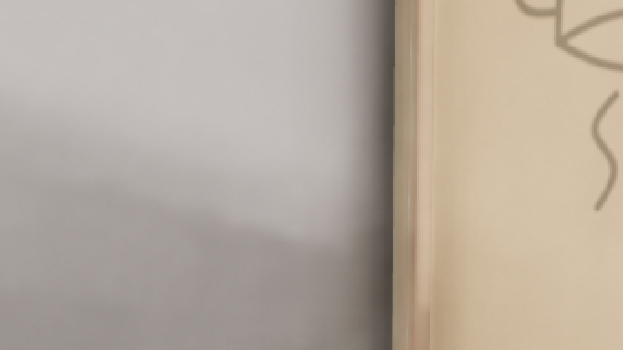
the spot at 425,265 camera distance ... 17.8 cm
the spot at 428,234 camera distance ... 17.7 cm
the spot at 551,88 camera distance ... 19.8 cm
the spot at 487,245 camera distance ... 19.8 cm
the spot at 580,336 camera distance ... 20.8 cm
the spot at 458,195 camera distance ... 19.4 cm
